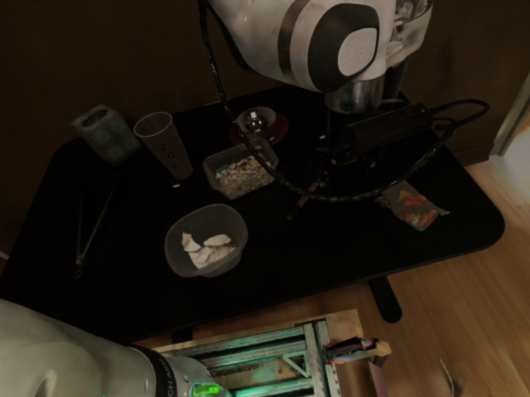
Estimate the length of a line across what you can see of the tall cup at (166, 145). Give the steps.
Real size: about 8.2 cm
Opposite edges: (155, 156), (178, 135)
Apparent size = sqrt((178 - 155)^2 + (156 - 135)^2) = 31 px
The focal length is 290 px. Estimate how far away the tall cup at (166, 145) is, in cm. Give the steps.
Distance from the camera = focal length * real size / apparent size = 290 * 8.2 / 31 = 76.7 cm
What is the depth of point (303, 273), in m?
0.627
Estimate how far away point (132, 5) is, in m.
0.805
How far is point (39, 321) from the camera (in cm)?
15.1
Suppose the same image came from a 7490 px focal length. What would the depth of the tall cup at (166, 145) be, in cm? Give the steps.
Distance from the camera = focal length * real size / apparent size = 7490 * 8.2 / 31 = 1981.2 cm
